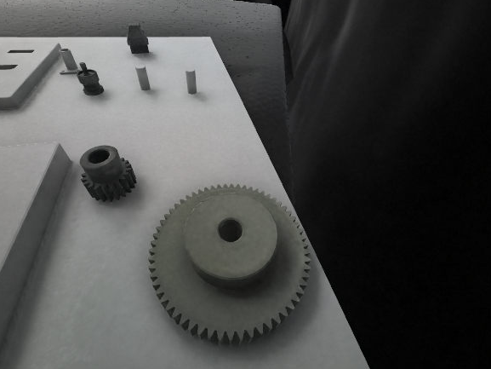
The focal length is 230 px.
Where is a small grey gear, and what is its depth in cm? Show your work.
Pixel: (104, 170)
Opposite edges: (93, 147), (119, 198)
Apparent size = √((119 − 93)² + (198 − 147)²) = 57 px
True size ≈ 2.6 cm
Depth = focal length × true size / apparent size = 230 × 2.6 / 57 = 10.5 cm
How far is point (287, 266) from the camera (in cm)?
8.4
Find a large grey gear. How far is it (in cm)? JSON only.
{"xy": [200, 256], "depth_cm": 7.4}
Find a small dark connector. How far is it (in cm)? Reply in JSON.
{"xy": [88, 89], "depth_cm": 17.5}
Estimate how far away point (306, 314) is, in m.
0.082
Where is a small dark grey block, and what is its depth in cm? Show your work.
Pixel: (135, 39)
Opposite edges: (127, 38), (147, 38)
Apparent size = 147 − 127 = 20 px
True size ≈ 2.0 cm
Depth = focal length × true size / apparent size = 230 × 2.0 / 20 = 23.0 cm
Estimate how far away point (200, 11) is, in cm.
42.9
